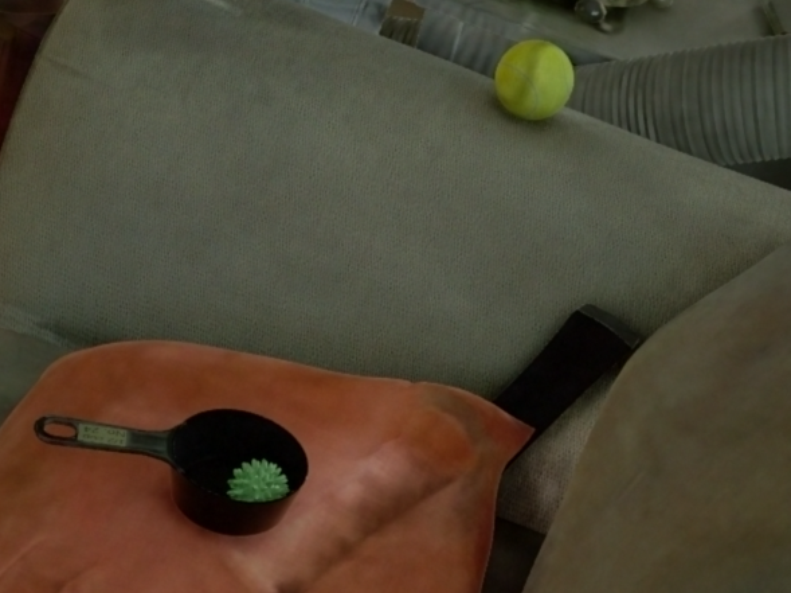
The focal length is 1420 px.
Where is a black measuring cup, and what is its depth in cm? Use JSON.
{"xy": [207, 455], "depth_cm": 92.7}
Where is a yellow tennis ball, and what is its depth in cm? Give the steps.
Location: (544, 67)
Edges: (534, 40), (534, 119)
Span in pixels = 119 - 40 = 79 px
Physical span ≈ 6.3 cm
Distance from the camera = focal length * physical span / span in pixels = 1420 * 6.3 / 79 = 113.2 cm
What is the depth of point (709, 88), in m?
1.339
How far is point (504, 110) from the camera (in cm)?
119.1
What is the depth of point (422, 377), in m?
1.177
